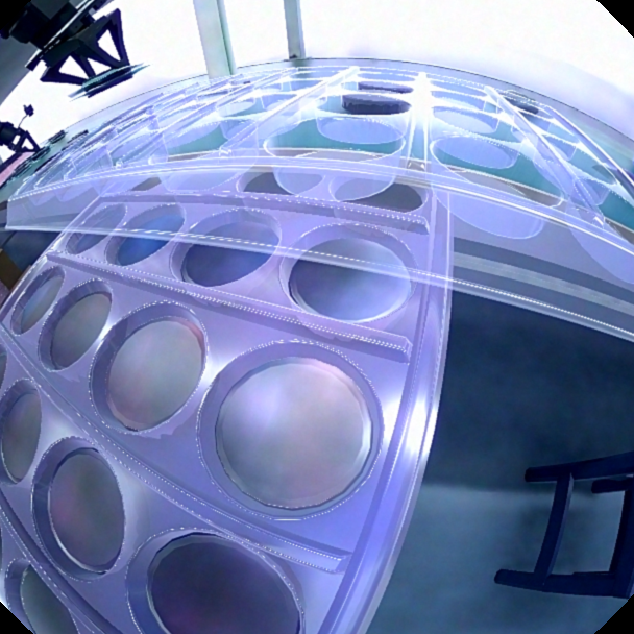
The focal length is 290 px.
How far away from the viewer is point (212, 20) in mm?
249

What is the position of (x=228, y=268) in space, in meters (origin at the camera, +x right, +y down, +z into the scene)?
(-0.049, -0.027, 0.155)

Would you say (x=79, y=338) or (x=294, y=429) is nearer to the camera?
(x=294, y=429)

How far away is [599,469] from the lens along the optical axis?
351mm

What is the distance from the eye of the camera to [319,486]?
9.1cm

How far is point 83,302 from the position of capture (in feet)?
0.499

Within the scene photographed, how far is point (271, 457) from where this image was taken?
98mm

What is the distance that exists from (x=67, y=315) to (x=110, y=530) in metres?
0.141

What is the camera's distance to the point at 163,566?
71 millimetres

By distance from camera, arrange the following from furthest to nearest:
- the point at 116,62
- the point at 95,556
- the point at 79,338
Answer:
1. the point at 116,62
2. the point at 79,338
3. the point at 95,556

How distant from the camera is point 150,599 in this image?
62 mm

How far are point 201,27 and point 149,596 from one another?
59.1 cm

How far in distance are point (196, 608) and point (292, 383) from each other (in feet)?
0.334

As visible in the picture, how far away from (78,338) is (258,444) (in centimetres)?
13.2

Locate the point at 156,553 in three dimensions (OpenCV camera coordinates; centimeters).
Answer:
(-6.2, 9.2, 7.5)

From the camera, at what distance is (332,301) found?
0.137m

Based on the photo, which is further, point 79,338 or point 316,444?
point 79,338
